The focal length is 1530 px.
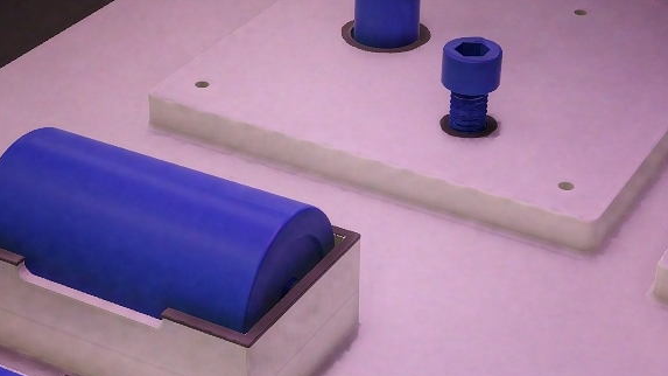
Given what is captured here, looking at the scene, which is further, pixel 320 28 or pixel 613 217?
pixel 320 28

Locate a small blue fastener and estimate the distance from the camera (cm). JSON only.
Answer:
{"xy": [464, 70], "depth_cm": 32.7}

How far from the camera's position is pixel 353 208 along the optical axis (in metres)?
0.326

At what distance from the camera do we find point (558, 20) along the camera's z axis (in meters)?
0.388

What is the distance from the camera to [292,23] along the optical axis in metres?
0.384

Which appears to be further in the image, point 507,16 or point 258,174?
point 507,16

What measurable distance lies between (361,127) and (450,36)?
0.052 meters

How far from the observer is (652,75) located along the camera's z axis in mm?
362

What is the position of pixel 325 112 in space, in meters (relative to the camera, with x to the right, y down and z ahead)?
(-0.002, -0.017, 0.344)

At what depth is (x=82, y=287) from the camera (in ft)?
0.885

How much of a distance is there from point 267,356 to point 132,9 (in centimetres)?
17.6

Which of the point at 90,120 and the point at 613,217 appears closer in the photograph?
the point at 613,217

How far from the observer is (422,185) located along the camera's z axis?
1.061 feet

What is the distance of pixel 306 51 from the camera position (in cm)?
37.1

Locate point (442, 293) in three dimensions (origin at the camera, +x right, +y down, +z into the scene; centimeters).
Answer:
(2.1, 2.1, 30.0)

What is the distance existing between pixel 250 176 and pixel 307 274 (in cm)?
7.2

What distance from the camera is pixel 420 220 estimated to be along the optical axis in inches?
12.70
